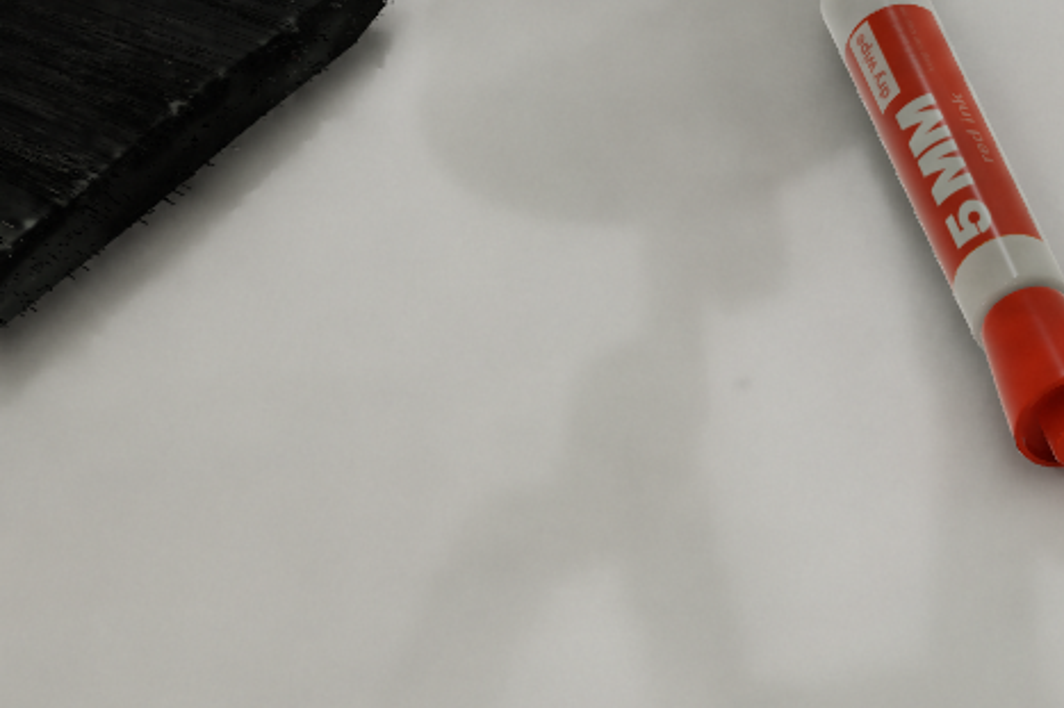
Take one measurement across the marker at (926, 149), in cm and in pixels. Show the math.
Actual size ≈ 1.7 cm
Edges: (893, 165), (988, 120)
Apparent size = √((988 − 893)² + (165 − 120)²) = 105 px
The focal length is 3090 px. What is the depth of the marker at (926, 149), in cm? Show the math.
Depth = focal length × actual size / apparent size = 3090 × 1.7 / 105 = 50.0 cm
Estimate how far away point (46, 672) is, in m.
0.46
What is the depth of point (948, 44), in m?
0.52
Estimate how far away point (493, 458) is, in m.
0.48
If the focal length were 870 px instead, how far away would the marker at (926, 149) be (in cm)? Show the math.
Depth = focal length × actual size / apparent size = 870 × 1.7 / 105 = 14.1 cm
